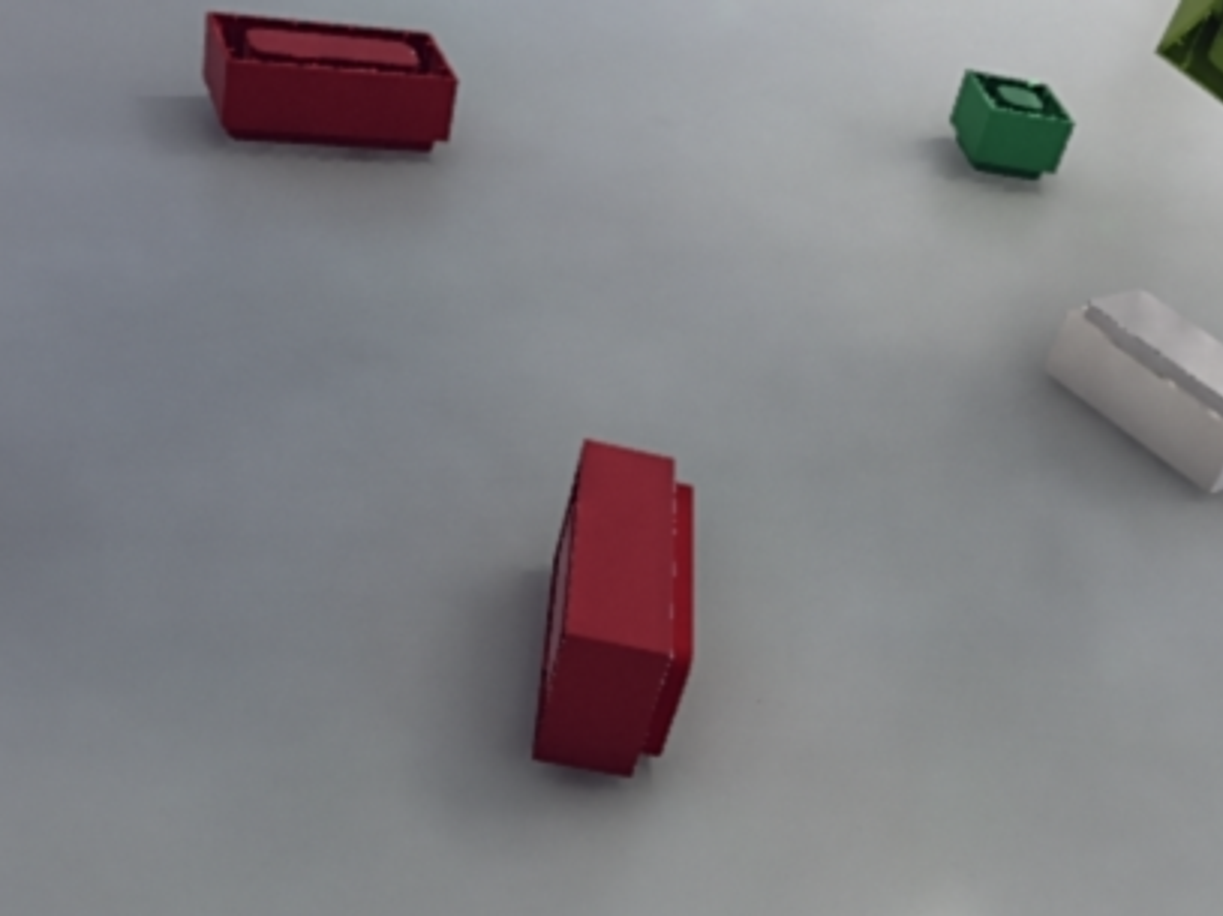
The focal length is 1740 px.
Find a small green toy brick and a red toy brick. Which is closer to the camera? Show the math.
Small green toy brick: at (990, 121), depth ≈ 58.6 cm
Red toy brick: at (347, 106), depth ≈ 48.1 cm
Depths: 48.1 < 58.6
Closer to the camera: red toy brick
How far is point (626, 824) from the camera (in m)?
0.320
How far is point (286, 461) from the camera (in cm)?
37.6
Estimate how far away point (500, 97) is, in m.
0.547
